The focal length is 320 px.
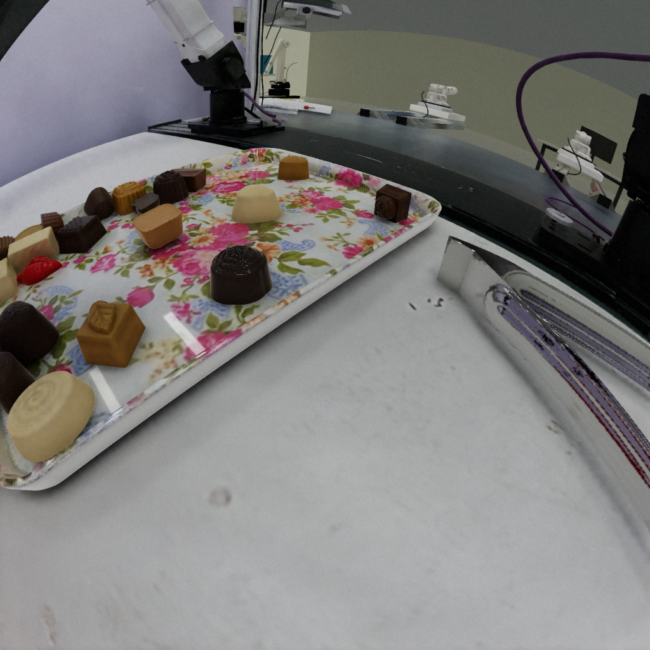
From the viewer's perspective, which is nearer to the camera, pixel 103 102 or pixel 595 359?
pixel 595 359

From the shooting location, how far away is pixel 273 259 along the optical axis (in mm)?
161

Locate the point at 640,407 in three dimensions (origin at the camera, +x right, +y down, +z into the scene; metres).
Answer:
(0.171, 0.044, 0.108)

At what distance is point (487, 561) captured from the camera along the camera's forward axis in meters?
0.068

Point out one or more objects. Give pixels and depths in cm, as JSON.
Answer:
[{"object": "dark round chocolate", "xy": [233, 273], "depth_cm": 12.5}, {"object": "small tan chocolate", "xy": [120, 326], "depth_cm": 10.1}, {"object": "cream chocolate", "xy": [49, 426], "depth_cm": 7.1}]

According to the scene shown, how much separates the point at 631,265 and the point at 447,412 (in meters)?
0.234

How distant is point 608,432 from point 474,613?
7.7 centimetres

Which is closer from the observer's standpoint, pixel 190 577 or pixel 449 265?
pixel 190 577

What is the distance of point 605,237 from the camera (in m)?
0.300

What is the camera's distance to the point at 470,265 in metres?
0.147

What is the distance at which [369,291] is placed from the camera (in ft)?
0.513

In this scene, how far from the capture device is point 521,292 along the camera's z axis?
148mm

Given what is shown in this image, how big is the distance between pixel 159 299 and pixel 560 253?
0.972 ft

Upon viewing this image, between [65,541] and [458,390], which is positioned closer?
[65,541]

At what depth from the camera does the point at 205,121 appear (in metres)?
0.503

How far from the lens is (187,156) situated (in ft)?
1.124

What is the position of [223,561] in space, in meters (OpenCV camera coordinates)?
(-0.027, 0.064, 0.067)

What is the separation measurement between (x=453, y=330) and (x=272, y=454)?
0.318 feet
